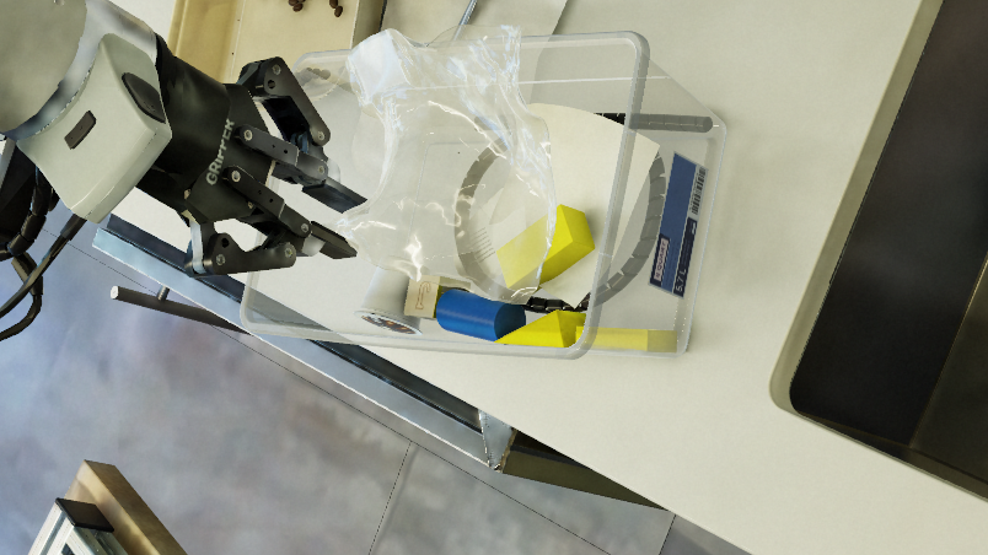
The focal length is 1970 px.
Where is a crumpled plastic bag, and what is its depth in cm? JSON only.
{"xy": [444, 106], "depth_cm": 112.0}
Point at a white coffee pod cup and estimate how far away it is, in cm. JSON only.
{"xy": [393, 294], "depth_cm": 135.6}
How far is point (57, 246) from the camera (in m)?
1.031
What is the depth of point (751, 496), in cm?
115.9
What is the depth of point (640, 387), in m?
1.238
